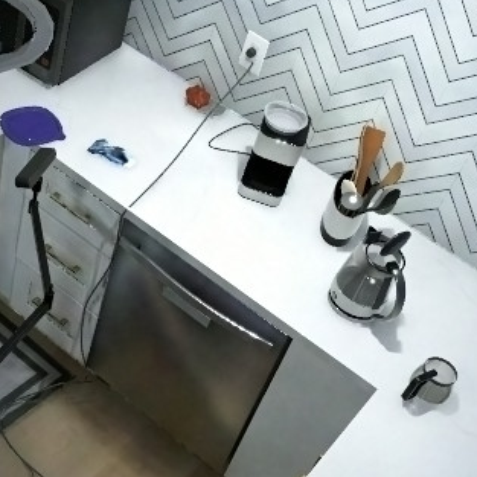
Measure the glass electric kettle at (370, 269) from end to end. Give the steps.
Actual size ≈ 24.7 cm
Endpoints: (363, 318), (377, 230)
Size in the image = √((377 - 363)² + (318 - 230)²) = 89 px
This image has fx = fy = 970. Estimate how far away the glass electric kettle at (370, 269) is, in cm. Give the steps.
Distance from the camera = focal length · actual size / size in the image = 970 · 24.7 / 89 = 269.2 cm
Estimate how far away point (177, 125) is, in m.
3.13
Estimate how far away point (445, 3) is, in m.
2.57
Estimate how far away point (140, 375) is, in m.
3.24
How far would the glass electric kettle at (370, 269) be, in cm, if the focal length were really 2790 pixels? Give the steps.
Distance from the camera = focal length · actual size / size in the image = 2790 · 24.7 / 89 = 774.3 cm
